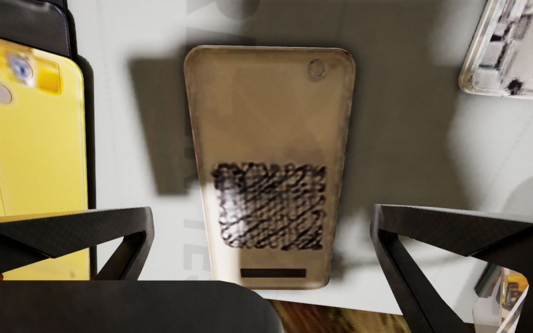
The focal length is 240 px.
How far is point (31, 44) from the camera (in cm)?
9.9
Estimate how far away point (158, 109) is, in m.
0.113
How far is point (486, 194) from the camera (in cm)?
12.8
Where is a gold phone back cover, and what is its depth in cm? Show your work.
Location: (243, 151)
Edges: (197, 166), (343, 169)
Apparent span = sqrt((343 - 197)**2 + (169 - 166)**2) = 146 px
Actual span ~ 7.1 cm
Depth = focal length * actual span / apparent span = 240 * 7.1 / 146 = 11.7 cm
